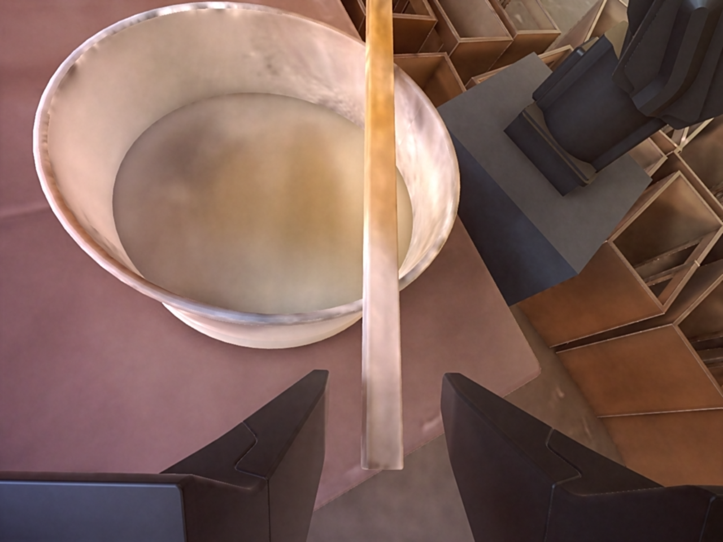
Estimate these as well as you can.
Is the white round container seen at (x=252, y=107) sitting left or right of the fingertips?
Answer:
left
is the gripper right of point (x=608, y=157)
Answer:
no
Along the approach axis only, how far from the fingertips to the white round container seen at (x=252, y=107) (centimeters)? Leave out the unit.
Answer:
9.7
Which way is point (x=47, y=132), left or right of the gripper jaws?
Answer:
left
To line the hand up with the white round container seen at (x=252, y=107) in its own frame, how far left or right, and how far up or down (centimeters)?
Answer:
5.2 left; 8.0 up
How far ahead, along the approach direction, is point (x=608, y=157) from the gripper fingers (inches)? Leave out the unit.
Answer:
7.2
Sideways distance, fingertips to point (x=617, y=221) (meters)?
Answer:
0.175 right
